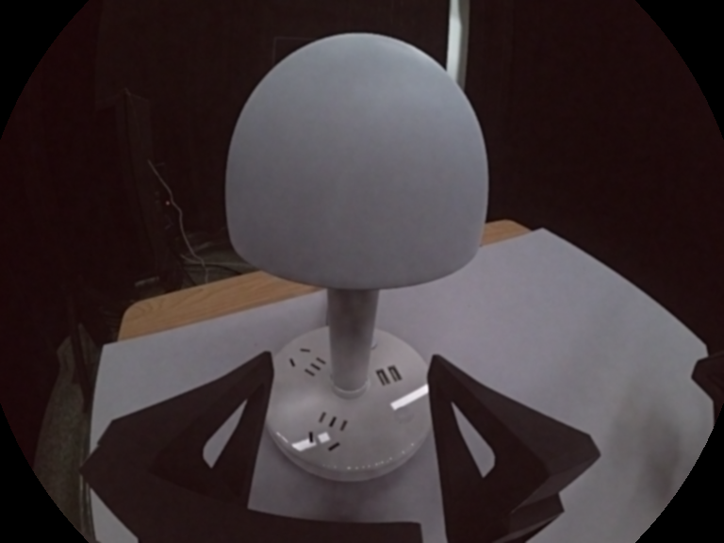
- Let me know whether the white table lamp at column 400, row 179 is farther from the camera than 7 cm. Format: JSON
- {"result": false}
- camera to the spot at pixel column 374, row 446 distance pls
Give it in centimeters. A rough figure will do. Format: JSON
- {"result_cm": 12}
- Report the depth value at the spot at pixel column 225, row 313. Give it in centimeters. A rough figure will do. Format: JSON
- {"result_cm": 27}
